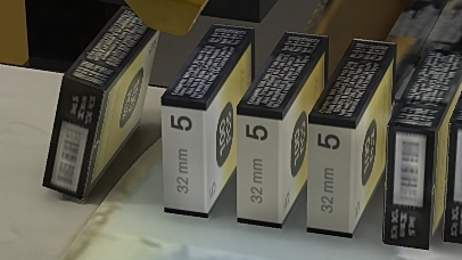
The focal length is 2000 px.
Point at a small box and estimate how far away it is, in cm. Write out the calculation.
Location: (124, 49)
Edges: (79, 199), (122, 5)
Size in pixels = sqrt((122 - 79)^2 + (199 - 5)^2) = 199 px
Actual size: about 8.3 cm
Depth = focal length * actual size / size in pixels = 2000 * 8.3 / 199 = 83.4 cm
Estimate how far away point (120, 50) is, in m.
0.774
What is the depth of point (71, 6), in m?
0.957
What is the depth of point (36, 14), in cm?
96.7
